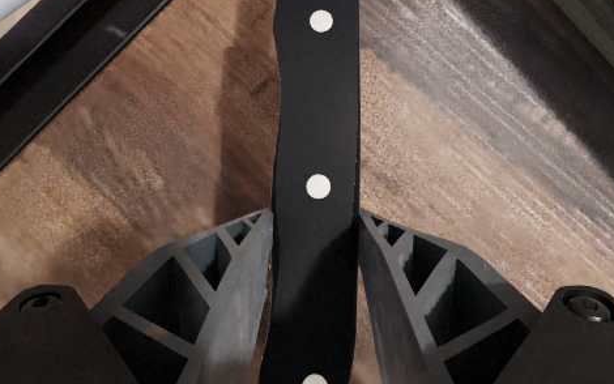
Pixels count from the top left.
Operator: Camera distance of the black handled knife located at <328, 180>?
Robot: 109 millimeters
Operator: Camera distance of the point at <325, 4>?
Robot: 108 millimeters
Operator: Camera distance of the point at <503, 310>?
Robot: 69 millimeters
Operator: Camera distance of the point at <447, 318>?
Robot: 83 millimeters
